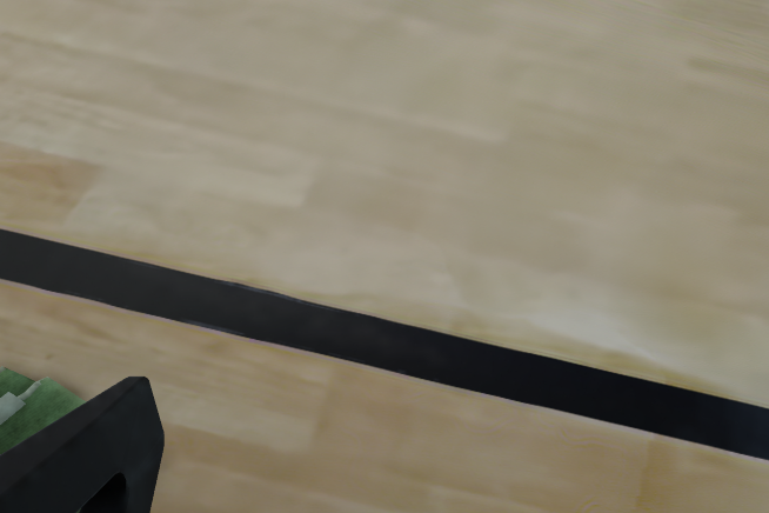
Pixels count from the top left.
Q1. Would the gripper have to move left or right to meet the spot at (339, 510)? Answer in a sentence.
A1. For alignment with the spot at (339, 510), the direction of travel is left.

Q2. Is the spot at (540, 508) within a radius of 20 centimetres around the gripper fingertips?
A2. No

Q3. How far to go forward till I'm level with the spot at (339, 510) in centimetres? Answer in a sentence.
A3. The approach depth from the fingertips to the spot at (339, 510) is about 19.8 centimetres.

